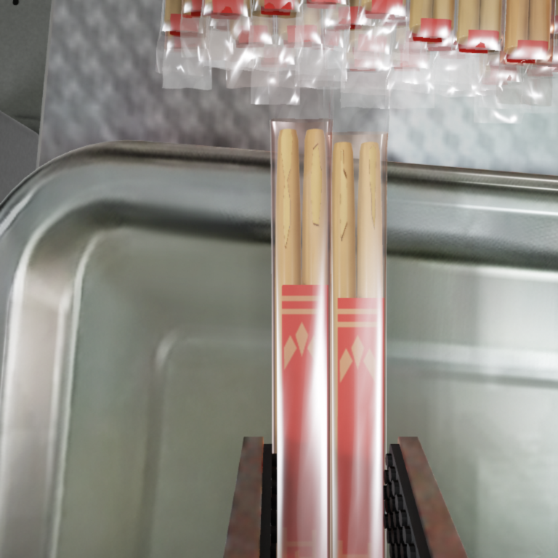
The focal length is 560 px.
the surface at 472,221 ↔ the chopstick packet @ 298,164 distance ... 6.5 cm.
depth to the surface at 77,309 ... 17.4 cm.
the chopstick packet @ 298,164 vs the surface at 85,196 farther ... The surface at 85,196.
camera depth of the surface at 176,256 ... 17.4 cm.
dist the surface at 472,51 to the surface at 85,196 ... 11.9 cm.
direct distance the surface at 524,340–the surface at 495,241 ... 3.2 cm.
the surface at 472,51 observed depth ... 16.1 cm.
